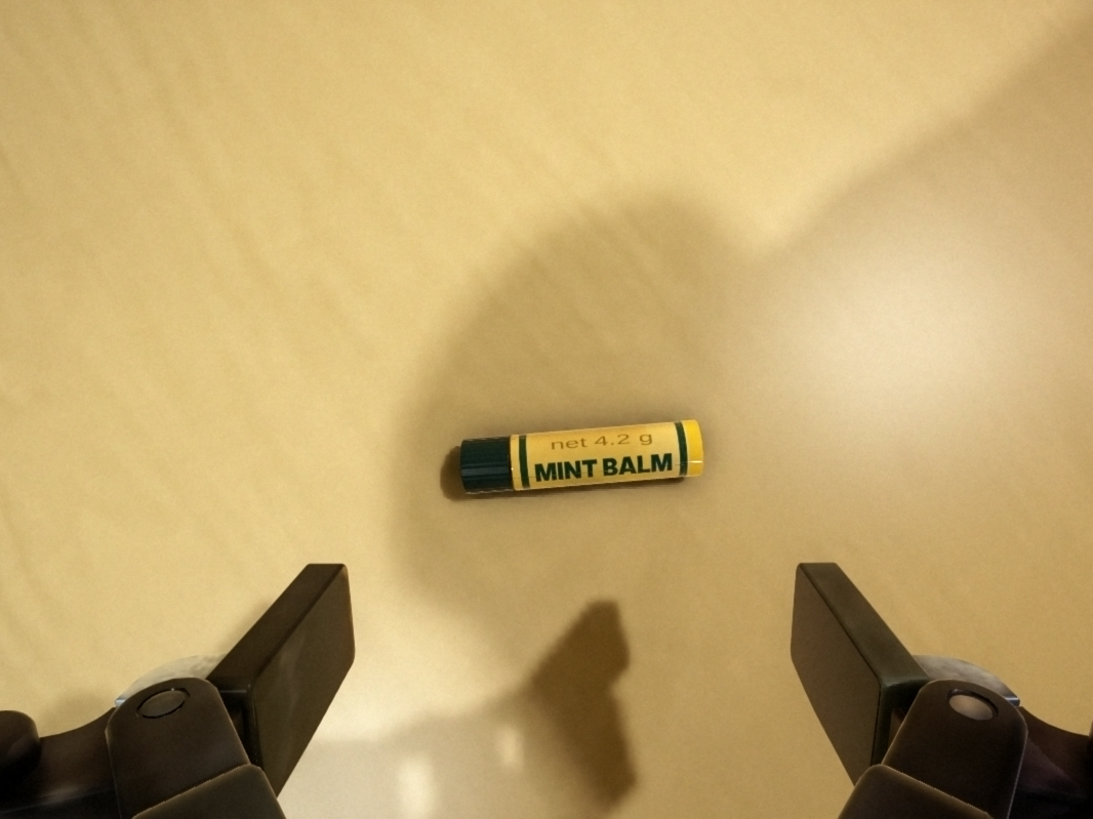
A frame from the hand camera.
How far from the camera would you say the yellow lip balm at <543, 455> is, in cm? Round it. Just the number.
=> 18
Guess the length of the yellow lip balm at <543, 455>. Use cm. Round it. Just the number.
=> 5
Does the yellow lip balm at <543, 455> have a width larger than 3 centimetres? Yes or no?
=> No
